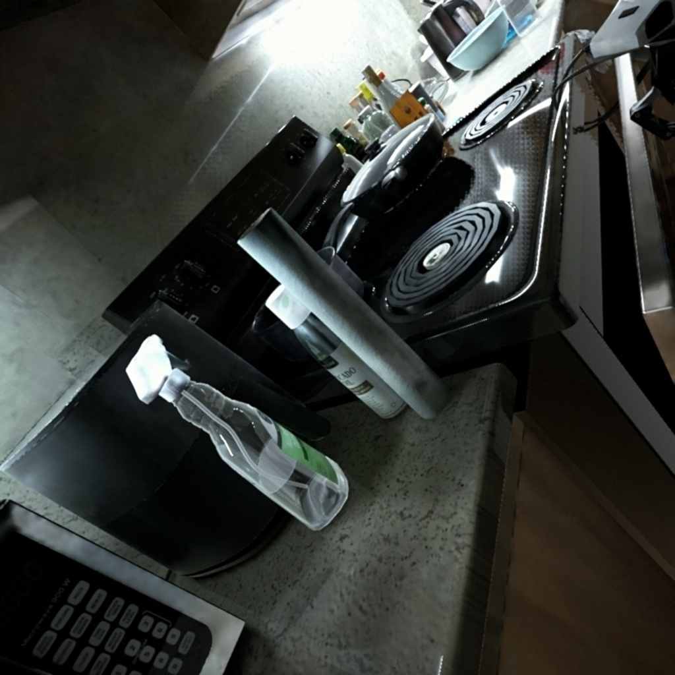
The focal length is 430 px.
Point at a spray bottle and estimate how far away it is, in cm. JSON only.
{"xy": [296, 465], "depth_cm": 44.8}
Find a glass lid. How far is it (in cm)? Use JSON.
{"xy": [383, 157], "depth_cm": 89.5}
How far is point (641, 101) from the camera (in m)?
0.539
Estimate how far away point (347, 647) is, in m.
0.354
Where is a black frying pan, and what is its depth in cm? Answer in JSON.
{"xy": [402, 187], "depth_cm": 87.0}
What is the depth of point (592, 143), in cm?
72.9
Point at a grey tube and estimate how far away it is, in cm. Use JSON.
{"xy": [350, 328], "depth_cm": 41.2}
